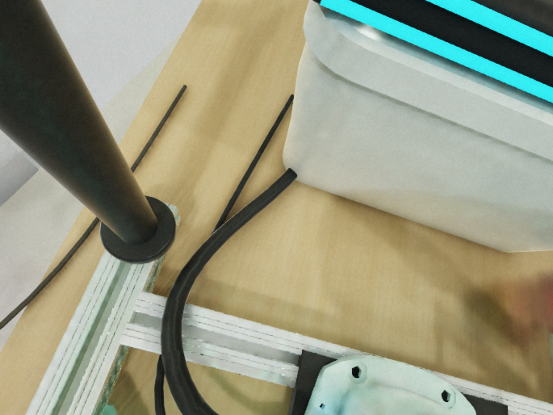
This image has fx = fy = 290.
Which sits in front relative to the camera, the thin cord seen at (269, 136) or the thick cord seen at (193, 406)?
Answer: the thick cord
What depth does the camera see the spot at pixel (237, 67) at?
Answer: roughly 36.3 cm
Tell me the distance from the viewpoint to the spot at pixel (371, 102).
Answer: roughly 16.4 cm
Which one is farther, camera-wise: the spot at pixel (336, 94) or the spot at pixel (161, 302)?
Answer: the spot at pixel (161, 302)
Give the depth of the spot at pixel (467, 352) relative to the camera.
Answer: roughly 29.5 cm
